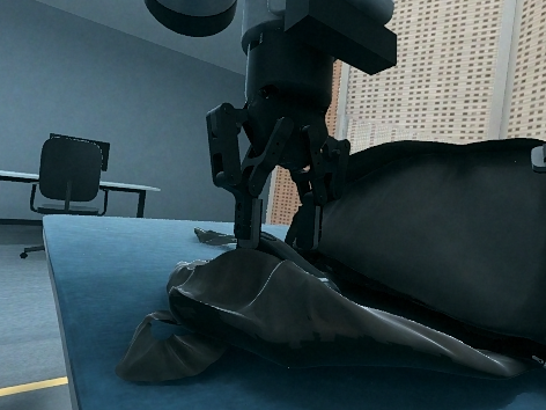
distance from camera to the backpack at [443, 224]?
approximately 0.29 metres
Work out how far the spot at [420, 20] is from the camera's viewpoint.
approximately 0.96 metres
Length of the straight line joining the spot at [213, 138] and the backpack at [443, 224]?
approximately 0.21 metres
